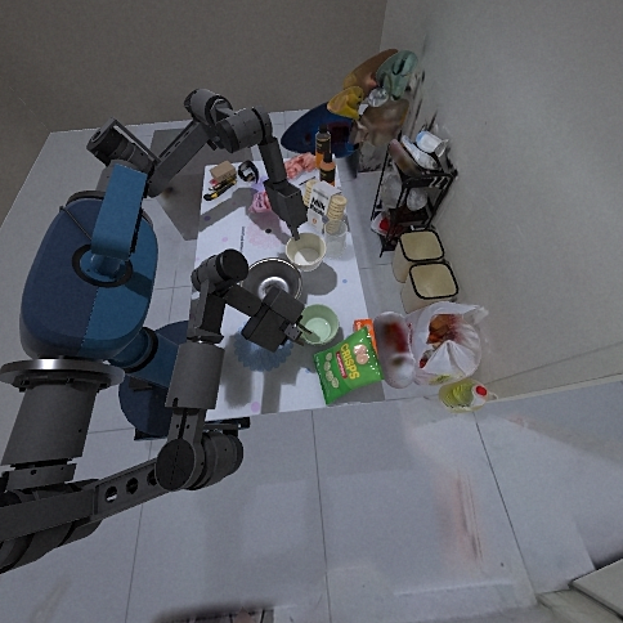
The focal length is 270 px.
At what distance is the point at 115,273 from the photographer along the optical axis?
1.649 ft

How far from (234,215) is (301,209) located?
0.448 metres

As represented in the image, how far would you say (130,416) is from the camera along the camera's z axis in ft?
3.876

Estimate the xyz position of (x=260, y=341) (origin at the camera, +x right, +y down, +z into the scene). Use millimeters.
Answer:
(-118, 67, 618)

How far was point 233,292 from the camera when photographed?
54.2 centimetres

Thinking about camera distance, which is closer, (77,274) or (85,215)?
(77,274)

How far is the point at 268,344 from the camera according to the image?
0.633 metres

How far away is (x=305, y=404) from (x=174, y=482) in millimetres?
396

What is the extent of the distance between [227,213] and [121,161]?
38.5cm

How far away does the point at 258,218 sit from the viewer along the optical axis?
0.999 meters

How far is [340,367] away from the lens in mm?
683

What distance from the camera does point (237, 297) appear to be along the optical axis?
1.804 feet

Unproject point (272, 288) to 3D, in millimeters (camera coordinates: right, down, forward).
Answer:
(-94, -53, 631)

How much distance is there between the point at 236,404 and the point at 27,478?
39.7 centimetres

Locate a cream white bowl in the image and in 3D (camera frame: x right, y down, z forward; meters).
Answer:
[310,246], at (-0.006, -0.198, 0.818)

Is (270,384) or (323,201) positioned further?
(323,201)

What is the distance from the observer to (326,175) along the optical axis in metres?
0.926

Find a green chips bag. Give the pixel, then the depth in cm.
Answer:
[331, 368], 70.5 cm

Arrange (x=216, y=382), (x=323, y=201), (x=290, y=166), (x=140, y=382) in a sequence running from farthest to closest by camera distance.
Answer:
1. (x=140, y=382)
2. (x=290, y=166)
3. (x=323, y=201)
4. (x=216, y=382)
